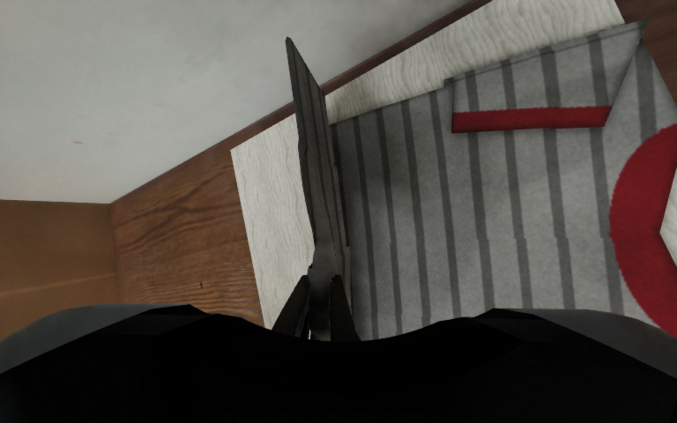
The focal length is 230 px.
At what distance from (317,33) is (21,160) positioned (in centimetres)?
54.8

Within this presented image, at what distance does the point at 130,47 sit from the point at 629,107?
1.483 feet

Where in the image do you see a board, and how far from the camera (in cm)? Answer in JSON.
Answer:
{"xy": [381, 85], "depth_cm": 24.8}

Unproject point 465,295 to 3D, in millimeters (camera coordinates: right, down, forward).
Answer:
(112, 74, 206)

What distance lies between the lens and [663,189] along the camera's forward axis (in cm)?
15.8

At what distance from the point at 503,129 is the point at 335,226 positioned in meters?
0.16

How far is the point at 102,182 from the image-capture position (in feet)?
1.80

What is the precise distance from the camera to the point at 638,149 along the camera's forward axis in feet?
0.53

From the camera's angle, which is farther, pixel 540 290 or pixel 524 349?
pixel 540 290

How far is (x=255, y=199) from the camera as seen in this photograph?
0.32 metres

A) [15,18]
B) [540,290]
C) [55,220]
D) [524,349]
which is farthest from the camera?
[55,220]

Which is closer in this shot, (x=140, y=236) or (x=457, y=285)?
(x=457, y=285)

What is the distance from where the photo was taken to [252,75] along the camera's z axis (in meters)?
0.33

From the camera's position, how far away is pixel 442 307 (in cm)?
21.4

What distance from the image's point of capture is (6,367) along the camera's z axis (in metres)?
0.01

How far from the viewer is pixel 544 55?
183mm

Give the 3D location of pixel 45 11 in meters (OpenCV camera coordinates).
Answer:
(-0.259, -0.177, 0.207)

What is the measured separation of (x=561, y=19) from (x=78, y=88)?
0.51 m
